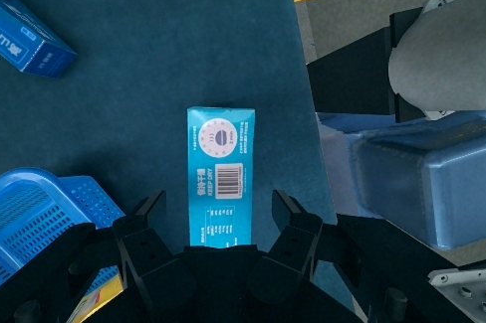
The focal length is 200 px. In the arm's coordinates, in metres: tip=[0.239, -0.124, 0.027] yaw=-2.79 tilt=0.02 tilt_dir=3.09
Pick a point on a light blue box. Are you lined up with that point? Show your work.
Light blue box: at (222, 178)
Spot straight below the gripper: (219, 194)
Offset right in the picture ≈ 0.002 m
Offset up in the picture ≈ 0.013 m
Picture right, in the arm's axes = (cos(yaw), sin(yaw)) = (cos(-2.79), sin(-2.79)) = (-0.939, -0.344)
Picture up, in the arm's axes = (-sin(yaw), cos(yaw)) = (0.344, -0.939)
Move = offset right × picture right + offset up × picture up = 0.002 × (-0.939, -0.344) + 0.013 × (0.344, -0.939) = (0.003, -0.013) m
New position = tip + move = (0.239, -0.124) + (0.003, -0.013) = (0.242, -0.137) m
Distance to move = √(0.003² + (-0.013)²) = 0.013 m
Lined up (within 0.02 m)? 0.013 < 0.02, so yes
